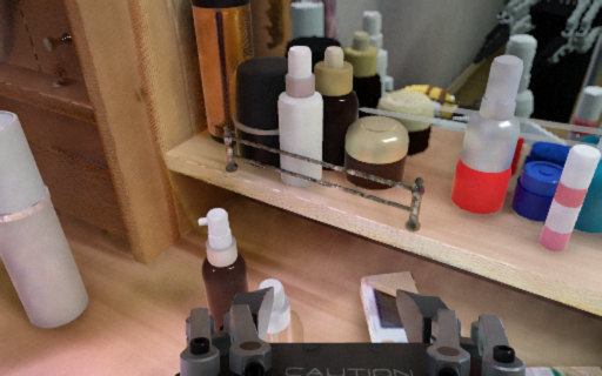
Along where the gripper points, the separation between its tips and the blue jar @ (523, 207) is 4.2 inches.
The vertical component of the white cosmetic bottle @ (307, 115)'s offset from the gripper axis, in the wrist image, is 3.9 inches up.
Measured from the fingertips, the thin metal rail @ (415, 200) is 4.3 inches away.
The off-center distance of the red-based bottle @ (492, 123) from the gripper centerline is 4.2 inches to the right.
To center the blue jar @ (523, 207) on the tool axis, the gripper moves 5.5 inches to the right and 1.3 inches up.
Looking at pixel (577, 195) and the tall white bottle @ (27, 255), the one closer to the robot's fingers is pixel (577, 195).
